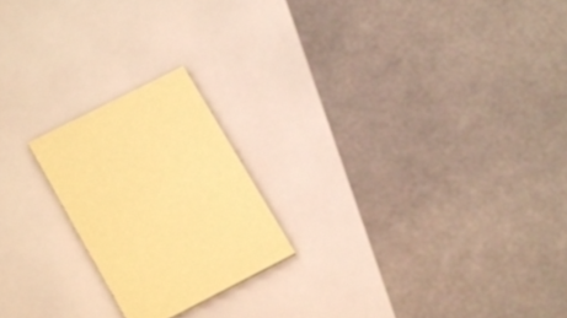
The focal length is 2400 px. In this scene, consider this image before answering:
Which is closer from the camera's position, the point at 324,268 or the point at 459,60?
the point at 324,268

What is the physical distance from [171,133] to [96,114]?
9.4cm

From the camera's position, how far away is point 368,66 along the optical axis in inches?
145.80

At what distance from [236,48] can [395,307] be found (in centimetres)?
75.3

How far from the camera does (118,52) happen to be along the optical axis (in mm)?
2913

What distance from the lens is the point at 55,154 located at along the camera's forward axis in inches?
112.21

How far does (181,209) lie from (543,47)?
106.2 cm

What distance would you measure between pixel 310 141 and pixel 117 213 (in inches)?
9.68

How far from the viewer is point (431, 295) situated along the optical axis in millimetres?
3545

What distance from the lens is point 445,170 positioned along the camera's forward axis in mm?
3629

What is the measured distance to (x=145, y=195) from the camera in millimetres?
2825

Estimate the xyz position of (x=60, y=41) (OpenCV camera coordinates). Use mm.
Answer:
(-271, -144, 2921)

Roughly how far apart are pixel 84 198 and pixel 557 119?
1.06 metres

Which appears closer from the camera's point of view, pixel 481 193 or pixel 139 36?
pixel 139 36

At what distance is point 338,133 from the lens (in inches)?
143.99

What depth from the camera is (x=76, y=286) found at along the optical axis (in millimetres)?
2787

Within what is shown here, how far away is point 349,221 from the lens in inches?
110.81

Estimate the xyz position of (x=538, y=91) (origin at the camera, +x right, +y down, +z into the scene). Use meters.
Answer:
(0.391, -0.104, 3.680)

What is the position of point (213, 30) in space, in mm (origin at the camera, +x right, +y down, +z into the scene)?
(-86, -158, 2923)

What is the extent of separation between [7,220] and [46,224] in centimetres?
4.5

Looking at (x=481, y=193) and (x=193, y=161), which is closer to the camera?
(x=193, y=161)
